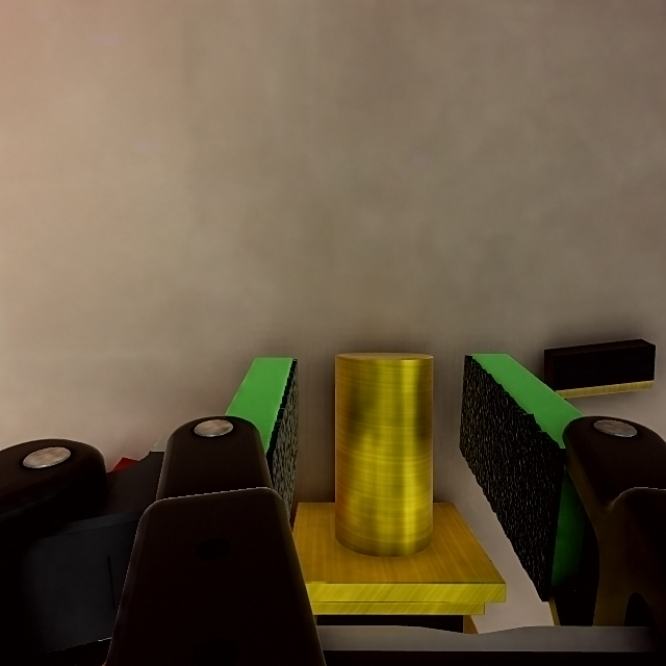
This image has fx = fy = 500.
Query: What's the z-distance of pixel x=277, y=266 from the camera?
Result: That's 12.0 cm.
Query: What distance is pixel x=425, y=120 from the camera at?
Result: That's 11.1 cm.
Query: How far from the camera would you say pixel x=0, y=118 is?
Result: I'd estimate 11.2 cm.
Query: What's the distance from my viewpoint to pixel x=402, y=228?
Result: 11.8 cm from the camera.
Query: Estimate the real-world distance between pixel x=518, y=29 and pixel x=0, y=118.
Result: Roughly 11.5 cm in a straight line.
